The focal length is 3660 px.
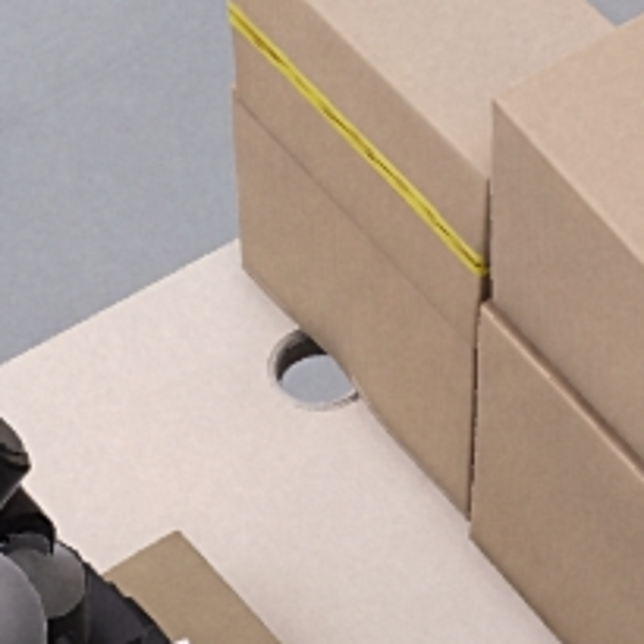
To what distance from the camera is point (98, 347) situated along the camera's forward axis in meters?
2.381

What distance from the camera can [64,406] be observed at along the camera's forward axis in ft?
7.715

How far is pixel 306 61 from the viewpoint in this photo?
2149mm

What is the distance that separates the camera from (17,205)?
11.249ft

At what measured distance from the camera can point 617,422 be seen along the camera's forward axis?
6.671 ft

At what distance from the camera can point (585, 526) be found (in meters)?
2.124

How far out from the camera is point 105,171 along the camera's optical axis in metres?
3.453

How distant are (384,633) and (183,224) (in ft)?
3.991

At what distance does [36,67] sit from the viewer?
139.24 inches

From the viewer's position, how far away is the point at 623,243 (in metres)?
1.908

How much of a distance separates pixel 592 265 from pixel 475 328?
0.183 meters

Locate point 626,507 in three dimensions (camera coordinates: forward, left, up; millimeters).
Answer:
(2061, -172, -104)

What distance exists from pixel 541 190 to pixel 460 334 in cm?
20.2

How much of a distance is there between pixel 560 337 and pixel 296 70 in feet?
0.816

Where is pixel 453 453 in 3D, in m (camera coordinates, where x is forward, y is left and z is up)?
(2.255, -0.081, -0.081)

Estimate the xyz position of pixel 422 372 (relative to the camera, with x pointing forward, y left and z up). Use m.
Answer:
(2.238, -0.061, -0.031)
